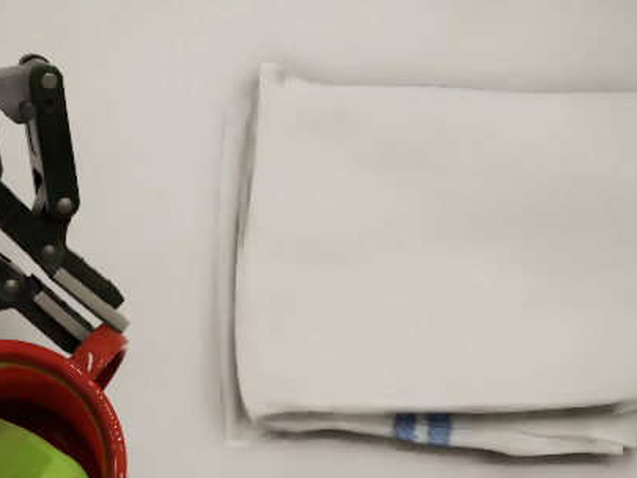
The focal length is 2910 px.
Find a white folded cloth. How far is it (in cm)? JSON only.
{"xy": [445, 202], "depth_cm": 117.2}
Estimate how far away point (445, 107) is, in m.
1.184
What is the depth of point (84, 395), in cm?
104.3
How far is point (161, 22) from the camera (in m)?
1.216
